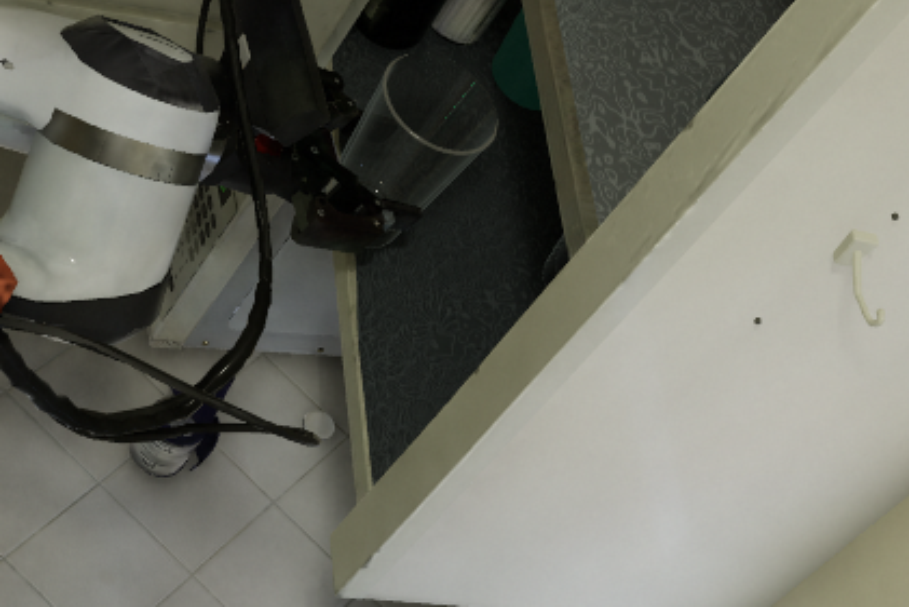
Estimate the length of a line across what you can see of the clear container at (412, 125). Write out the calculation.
Actual size ≈ 8.0 cm
Opposite edges: (375, 88), (459, 172)
Size in pixels = √((459 - 375)² + (172 - 88)²) = 119 px
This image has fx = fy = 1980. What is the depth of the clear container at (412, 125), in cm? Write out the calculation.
Depth = focal length × actual size / size in pixels = 1980 × 8.0 / 119 = 133.1 cm
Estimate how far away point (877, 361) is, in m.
1.18
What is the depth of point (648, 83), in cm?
126.6
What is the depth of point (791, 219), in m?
1.04
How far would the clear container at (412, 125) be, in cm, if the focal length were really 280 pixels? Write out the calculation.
Depth = focal length × actual size / size in pixels = 280 × 8.0 / 119 = 18.8 cm
